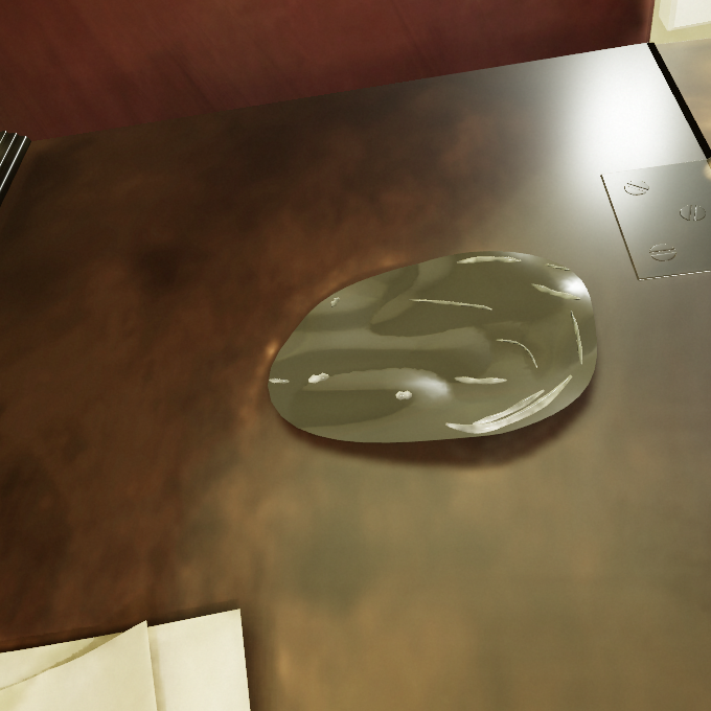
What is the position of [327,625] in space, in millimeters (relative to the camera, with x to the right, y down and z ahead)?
(-5, 50, 139)

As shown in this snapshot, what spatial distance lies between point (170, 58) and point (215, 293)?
0.10 meters

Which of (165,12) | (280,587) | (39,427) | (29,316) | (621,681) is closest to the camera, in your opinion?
(621,681)

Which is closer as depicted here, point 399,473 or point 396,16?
point 399,473

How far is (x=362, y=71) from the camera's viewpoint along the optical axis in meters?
0.25

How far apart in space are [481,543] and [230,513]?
0.174 feet

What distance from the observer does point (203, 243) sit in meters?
0.22

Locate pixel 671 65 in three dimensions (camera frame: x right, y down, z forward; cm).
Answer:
(10.1, -9.2, 23.8)

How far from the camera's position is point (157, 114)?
267mm

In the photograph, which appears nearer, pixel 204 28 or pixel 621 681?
pixel 621 681

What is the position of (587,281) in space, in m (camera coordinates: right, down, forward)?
(0.057, -0.018, 0.183)

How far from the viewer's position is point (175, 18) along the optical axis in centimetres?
24.1

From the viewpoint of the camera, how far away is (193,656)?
0.13 m

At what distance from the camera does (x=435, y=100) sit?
246mm

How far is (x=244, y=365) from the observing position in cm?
18.6

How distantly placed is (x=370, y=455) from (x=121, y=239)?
4.46 inches

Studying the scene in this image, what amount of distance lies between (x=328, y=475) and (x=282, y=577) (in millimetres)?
24

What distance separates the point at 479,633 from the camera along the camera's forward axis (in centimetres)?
13.3

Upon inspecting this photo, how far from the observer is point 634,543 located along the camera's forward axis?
0.14 m

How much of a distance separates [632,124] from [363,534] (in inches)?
5.85

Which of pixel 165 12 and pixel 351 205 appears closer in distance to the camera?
pixel 351 205

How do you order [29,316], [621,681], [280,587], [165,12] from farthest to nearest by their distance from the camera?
[165,12] → [29,316] → [280,587] → [621,681]

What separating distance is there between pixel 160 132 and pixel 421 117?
9.2 cm
